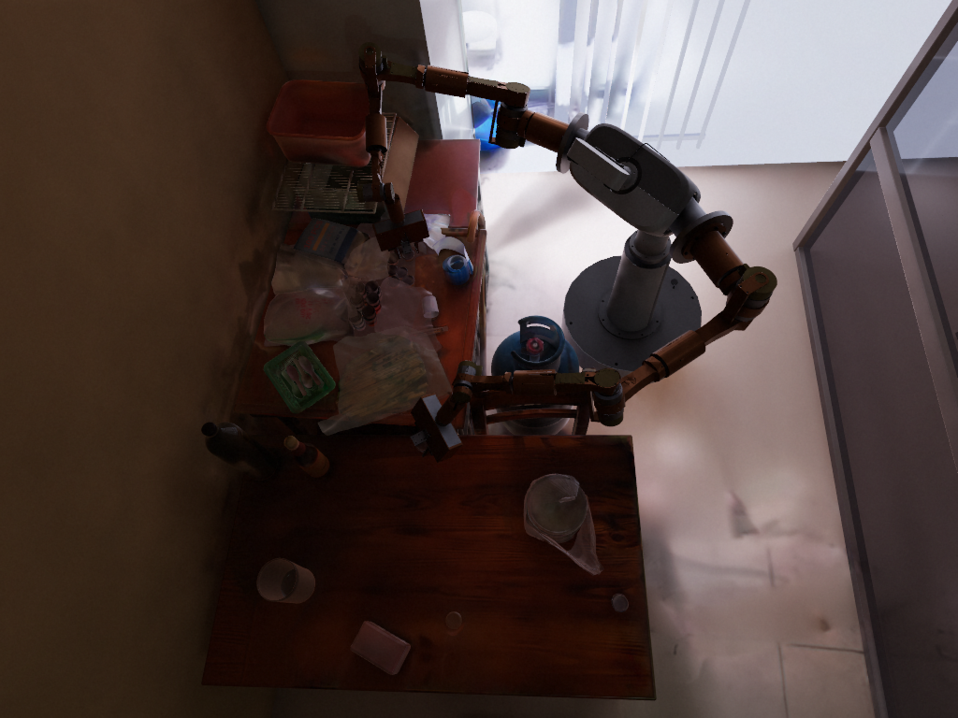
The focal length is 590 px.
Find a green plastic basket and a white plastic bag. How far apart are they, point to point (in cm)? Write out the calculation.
Green plastic basket: at (302, 347), depth ≈ 179.7 cm
White plastic bag: at (286, 317), depth ≈ 179.5 cm
Gap across the image ≈ 10.3 cm
Depth gap = 179.7 - 179.5 = 0.2 cm
Total distance = √(gap across the image² + depth gap²) = √(10.3² + 0.2²) = 10.3 cm
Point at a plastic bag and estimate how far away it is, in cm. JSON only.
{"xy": [552, 489], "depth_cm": 148.7}
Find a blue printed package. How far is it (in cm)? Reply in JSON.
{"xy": [326, 245], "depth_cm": 195.0}
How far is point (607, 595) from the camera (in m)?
1.55
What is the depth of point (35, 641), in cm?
110.0
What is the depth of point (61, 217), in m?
1.11
